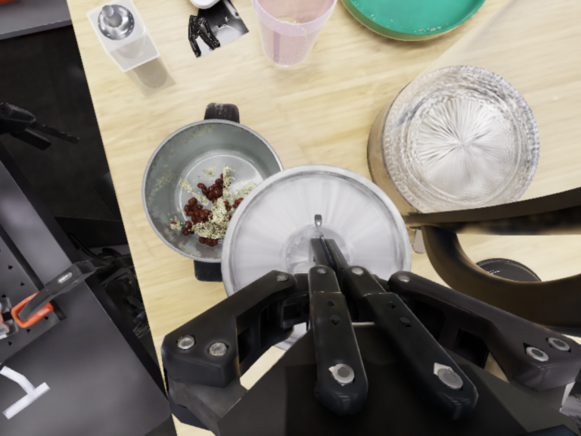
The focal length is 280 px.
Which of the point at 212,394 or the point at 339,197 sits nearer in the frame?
the point at 212,394

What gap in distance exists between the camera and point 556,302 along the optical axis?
14.6 centimetres

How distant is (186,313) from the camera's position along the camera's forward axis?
291 mm

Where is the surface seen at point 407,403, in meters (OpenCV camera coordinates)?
(0.028, 0.045, 0.070)

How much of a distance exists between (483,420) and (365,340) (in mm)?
32

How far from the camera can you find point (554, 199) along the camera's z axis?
0.524 ft

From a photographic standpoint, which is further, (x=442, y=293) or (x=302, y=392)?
(x=442, y=293)

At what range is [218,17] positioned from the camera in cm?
30.2

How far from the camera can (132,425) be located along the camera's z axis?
340 mm

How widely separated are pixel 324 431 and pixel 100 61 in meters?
0.37

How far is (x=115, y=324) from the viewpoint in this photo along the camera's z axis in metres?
0.34

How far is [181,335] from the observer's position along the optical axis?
83mm

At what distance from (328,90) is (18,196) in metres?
0.41

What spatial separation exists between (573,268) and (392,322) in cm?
38.6

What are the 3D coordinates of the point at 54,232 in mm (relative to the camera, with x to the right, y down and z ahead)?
(-308, 18, 346)

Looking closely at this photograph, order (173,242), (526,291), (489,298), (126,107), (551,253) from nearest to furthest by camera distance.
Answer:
(526,291) < (489,298) < (173,242) < (126,107) < (551,253)

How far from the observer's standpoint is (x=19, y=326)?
31.9 cm
